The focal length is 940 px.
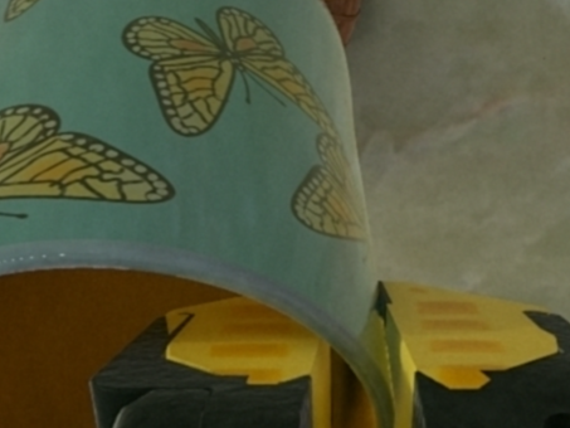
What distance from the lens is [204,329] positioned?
0.433ft

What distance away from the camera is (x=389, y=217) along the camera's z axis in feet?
0.980

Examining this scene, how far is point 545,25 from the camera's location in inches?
9.89

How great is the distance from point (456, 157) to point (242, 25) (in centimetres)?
13.3

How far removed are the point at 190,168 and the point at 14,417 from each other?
8.0 centimetres

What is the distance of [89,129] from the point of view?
0.433ft

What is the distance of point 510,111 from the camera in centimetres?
27.1

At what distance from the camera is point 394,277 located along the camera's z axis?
31.8cm

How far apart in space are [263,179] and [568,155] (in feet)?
0.568

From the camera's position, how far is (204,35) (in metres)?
0.157

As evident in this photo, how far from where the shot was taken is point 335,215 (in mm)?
143

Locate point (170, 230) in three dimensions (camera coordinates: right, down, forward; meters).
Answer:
(-0.014, 0.002, 0.118)

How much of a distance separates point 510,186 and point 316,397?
0.185 meters

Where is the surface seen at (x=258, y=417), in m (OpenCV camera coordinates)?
(-0.003, 0.021, 0.094)

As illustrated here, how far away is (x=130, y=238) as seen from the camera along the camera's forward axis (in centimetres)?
11.5

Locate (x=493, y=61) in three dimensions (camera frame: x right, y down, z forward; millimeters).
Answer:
(58, -42, 259)
